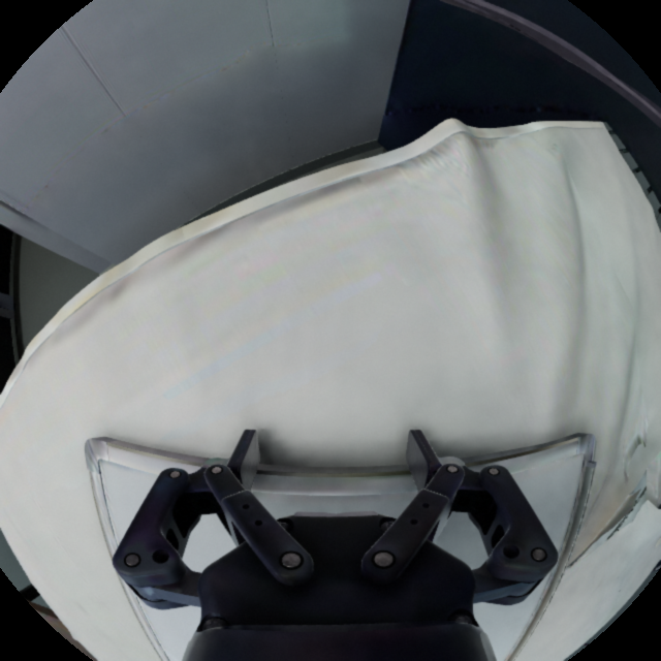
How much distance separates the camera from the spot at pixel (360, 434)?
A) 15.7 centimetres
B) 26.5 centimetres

A) 15.7 centimetres

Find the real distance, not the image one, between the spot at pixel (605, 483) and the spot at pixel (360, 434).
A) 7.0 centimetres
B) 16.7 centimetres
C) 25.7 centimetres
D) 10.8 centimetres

C) 25.7 centimetres

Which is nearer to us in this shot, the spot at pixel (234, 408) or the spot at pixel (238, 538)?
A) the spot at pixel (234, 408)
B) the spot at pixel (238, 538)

B) the spot at pixel (238, 538)

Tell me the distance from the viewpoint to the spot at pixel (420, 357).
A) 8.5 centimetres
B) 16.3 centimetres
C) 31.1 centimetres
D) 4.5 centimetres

B) 16.3 centimetres

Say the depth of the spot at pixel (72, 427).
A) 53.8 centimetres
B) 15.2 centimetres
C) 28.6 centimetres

B) 15.2 centimetres

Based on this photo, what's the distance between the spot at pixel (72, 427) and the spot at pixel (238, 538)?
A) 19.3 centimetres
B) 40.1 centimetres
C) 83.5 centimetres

A) 19.3 centimetres

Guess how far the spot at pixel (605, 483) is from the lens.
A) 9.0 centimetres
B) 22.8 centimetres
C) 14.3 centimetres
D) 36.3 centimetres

C) 14.3 centimetres

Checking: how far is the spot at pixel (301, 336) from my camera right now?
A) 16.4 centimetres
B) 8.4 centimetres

A) 16.4 centimetres

